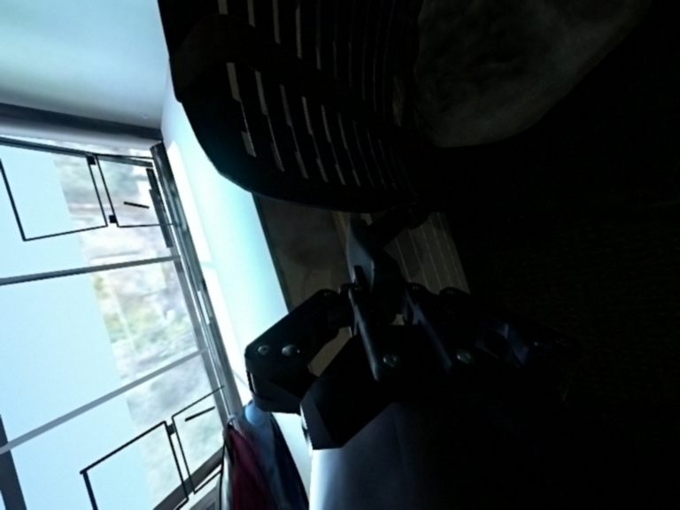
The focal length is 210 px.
Estimate the distance from the camera to the spot at (332, 337). Answer: 4.8 in.
i need the depth for the curved dark brown band at (227, 34) Answer: 7.4 in.
How far is the spot at (619, 132) located from the curved dark brown band at (227, 34)? Answer: 19.4 in.
How far away does the spot at (345, 88) sit from the point where this was shot? Answer: 10.7 in.
